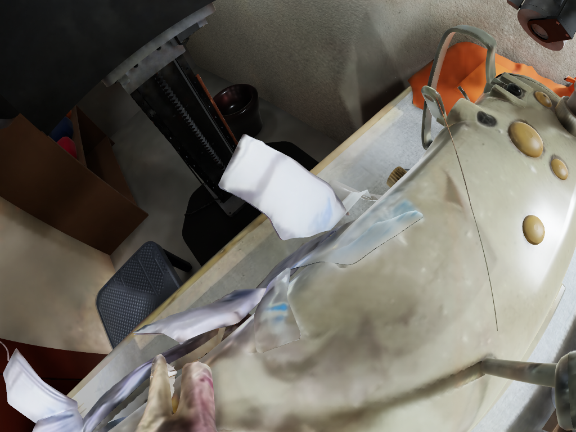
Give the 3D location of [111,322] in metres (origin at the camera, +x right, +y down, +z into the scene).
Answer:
(-0.684, 0.412, 0.842)

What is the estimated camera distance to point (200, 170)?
72.0 centimetres

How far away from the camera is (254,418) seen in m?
0.06

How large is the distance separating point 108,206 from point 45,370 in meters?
0.88

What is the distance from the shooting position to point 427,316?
6.4cm

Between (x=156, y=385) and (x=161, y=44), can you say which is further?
(x=161, y=44)

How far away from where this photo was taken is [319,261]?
86 millimetres

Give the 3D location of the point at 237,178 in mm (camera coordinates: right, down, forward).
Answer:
(-14, -10, 71)

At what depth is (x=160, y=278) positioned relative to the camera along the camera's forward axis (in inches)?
34.40

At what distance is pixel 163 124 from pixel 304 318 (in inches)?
24.23

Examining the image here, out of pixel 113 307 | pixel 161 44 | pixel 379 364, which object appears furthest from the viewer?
pixel 113 307

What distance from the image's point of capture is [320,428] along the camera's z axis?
0.06 metres

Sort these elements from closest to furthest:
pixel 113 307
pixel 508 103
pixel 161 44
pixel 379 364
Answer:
pixel 379 364, pixel 508 103, pixel 161 44, pixel 113 307

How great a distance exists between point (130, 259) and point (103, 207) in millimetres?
423

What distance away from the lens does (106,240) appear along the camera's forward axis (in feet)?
4.17

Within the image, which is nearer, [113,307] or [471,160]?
[471,160]

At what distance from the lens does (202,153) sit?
0.73 metres

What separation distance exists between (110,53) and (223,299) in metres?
0.28

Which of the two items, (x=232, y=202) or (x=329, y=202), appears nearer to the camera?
(x=329, y=202)

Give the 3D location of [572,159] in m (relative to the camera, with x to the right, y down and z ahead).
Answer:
(0.120, -0.024, 0.067)

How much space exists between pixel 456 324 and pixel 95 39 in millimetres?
335

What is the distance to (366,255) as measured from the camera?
3.07 inches

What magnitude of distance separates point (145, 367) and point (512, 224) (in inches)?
6.00
